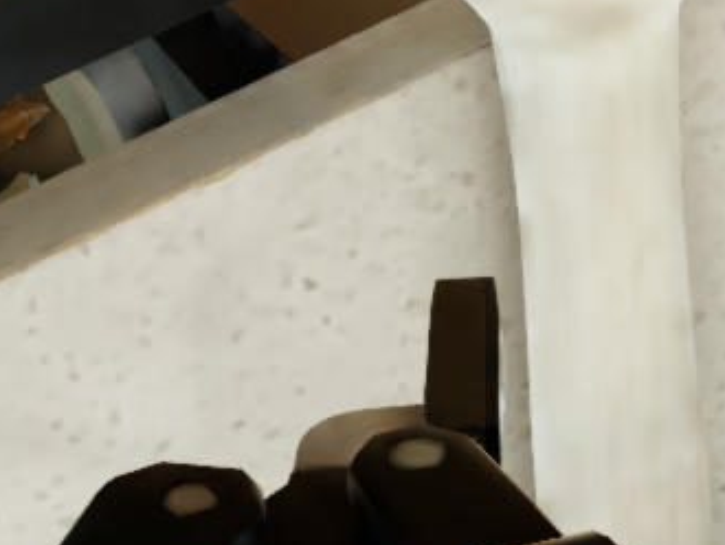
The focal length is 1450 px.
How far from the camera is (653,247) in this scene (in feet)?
0.799

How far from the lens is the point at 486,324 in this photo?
0.151 meters

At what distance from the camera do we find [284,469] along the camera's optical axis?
10.85 inches

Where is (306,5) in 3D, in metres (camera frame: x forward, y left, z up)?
(0.378, 0.014, 0.069)

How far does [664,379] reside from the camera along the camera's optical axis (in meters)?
0.253

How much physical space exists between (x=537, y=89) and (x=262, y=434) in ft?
0.277

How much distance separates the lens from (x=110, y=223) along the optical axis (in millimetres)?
249

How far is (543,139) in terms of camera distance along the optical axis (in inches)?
9.37

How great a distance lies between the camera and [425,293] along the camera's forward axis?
272mm

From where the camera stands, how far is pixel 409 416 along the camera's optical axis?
0.463 feet

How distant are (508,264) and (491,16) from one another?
0.058m

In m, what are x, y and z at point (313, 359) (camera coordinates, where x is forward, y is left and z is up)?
(0.269, 0.009, -0.016)

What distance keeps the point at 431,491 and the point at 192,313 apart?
0.477ft

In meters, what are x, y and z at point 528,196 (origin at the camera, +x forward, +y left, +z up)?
(0.247, -0.028, 0.013)

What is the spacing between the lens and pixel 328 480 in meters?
0.131
